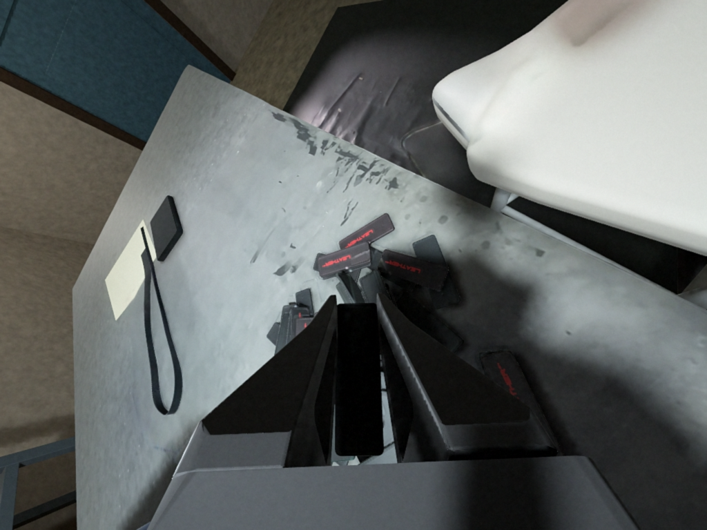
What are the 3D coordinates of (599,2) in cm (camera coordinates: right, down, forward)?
(29.8, -31.8, 28.1)

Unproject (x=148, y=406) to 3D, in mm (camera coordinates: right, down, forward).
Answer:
(-359, 247, 407)

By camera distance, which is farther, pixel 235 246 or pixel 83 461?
pixel 83 461

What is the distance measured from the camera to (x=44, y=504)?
91.5 centimetres

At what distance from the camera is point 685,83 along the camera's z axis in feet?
0.754

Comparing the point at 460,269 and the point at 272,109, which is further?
the point at 272,109

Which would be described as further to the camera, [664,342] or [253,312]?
[253,312]

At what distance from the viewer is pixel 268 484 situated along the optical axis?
3.6cm

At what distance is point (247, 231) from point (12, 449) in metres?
1.711

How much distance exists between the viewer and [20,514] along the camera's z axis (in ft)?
2.848

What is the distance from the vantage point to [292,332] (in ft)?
0.812

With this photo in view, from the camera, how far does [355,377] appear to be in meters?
0.108

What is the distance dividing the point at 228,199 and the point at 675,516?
55.1 cm

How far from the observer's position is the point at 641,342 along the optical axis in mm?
140

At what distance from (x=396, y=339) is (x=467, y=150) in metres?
0.352

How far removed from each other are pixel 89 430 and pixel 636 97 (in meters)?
1.066

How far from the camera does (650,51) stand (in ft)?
0.814
